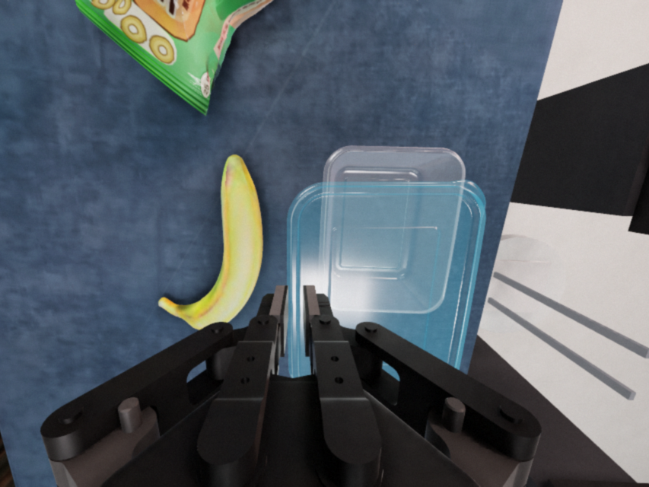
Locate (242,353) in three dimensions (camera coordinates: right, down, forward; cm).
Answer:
(-2.7, 3.6, 8.3)

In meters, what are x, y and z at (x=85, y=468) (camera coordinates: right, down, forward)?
(-0.058, 0.054, 0.058)

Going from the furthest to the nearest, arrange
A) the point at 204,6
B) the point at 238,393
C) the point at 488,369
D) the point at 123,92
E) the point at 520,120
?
the point at 488,369 > the point at 520,120 > the point at 123,92 > the point at 204,6 > the point at 238,393

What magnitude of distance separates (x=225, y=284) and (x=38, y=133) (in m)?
0.236

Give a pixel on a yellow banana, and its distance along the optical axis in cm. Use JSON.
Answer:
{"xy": [234, 275], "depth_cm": 24.3}

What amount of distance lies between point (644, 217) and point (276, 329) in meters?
0.375

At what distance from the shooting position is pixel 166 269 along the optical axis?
274mm

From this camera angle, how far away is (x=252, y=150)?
25.2 cm

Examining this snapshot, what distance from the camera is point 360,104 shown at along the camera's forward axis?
0.250 meters

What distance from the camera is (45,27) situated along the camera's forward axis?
8.37 inches

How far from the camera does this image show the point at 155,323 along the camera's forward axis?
0.944 ft

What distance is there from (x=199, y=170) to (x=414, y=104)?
0.213 metres

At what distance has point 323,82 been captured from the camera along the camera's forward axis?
243 millimetres

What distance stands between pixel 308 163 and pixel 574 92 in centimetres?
33.7

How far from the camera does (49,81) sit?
22.2 centimetres

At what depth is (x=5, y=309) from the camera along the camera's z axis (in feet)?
0.887

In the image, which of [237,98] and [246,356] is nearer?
[246,356]

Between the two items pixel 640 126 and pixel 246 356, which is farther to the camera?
pixel 640 126
